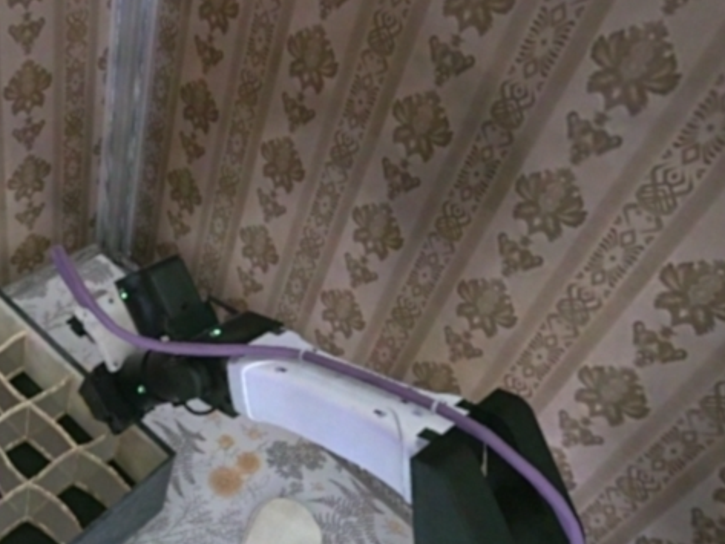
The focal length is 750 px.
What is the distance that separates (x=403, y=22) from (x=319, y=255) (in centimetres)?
29.7

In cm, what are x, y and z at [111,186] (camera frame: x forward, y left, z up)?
(104.2, 36.4, 12.5)

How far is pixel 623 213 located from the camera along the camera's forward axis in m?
0.687

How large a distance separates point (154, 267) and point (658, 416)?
48.0 cm

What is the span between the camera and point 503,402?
0.482 metres

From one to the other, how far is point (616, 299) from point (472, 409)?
0.959 feet

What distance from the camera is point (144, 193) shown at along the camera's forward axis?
1.067 meters

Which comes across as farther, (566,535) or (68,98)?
(68,98)

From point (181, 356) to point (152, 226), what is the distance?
0.541m

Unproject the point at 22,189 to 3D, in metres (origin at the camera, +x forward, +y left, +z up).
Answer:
(0.932, 0.450, 0.111)

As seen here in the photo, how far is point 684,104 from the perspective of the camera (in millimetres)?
625

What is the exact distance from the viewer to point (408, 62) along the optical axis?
0.738 m

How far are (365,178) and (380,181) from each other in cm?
1.9

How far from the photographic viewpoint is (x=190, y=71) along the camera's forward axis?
2.977 feet

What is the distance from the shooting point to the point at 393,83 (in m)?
0.757

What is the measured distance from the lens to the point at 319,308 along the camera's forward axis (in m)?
0.953

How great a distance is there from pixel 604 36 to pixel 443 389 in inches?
16.44

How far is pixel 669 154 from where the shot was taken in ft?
2.121

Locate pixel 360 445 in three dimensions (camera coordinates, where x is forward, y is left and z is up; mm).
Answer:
(498, 4, -114)
